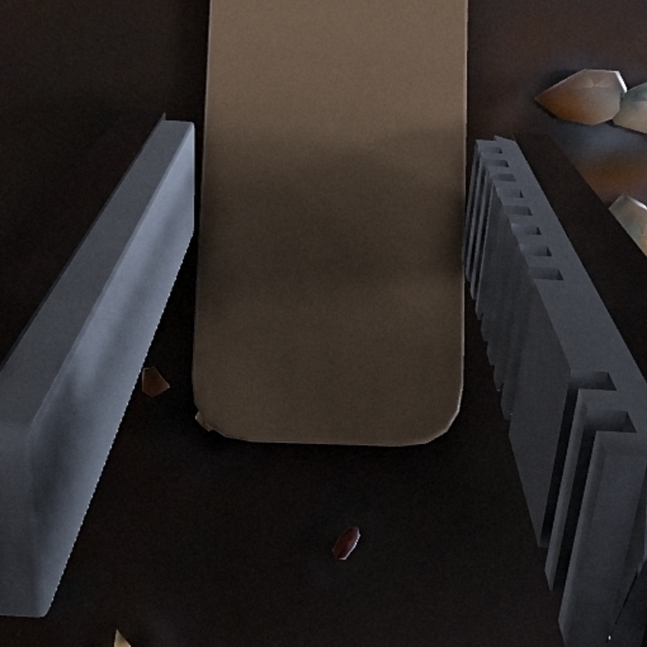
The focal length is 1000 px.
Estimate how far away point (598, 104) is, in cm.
10.9
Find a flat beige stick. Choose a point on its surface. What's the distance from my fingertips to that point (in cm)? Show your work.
Where the fingertips would meet: pixel (335, 185), depth ≈ 9.8 cm
Flat beige stick: pixel (322, 352), depth ≈ 9.6 cm
Forward = object depth − fingertip depth = 9.6 − 9.8 = -0.2 cm
Right of the fingertips ≈ -0.1 cm
Down from the fingertips ≈ 1.6 cm
Total distance = √(forward² + right² + down²) = √((-0.2)² + (-0.1)² + 1.6²) = 1.6 cm
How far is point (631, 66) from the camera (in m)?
0.11
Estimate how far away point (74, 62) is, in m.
0.11
